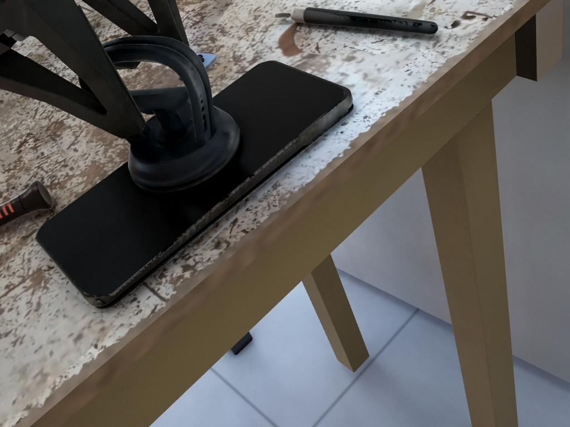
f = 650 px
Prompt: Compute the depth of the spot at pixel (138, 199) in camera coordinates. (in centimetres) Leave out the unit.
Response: 30.2

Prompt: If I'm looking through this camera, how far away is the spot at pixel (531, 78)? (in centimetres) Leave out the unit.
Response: 38.7

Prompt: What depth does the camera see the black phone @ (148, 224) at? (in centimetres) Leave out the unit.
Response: 28.7

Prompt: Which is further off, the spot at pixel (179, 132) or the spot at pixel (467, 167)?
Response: spot at pixel (467, 167)

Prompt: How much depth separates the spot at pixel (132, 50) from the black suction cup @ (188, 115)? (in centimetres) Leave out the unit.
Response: 4.8

